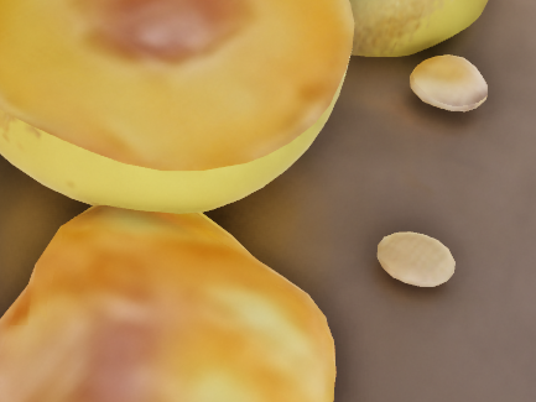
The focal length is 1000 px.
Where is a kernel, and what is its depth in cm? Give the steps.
Location: (432, 85)
Edge pixels: (410, 82), (486, 82)
Size in the image = 486 - 410 = 76 px
True size ≈ 1.3 cm
Depth = focal length × true size / size in the image = 1000 × 1.3 / 76 = 17.1 cm
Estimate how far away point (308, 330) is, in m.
0.12
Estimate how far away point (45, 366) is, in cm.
11.1
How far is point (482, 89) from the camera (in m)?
0.17
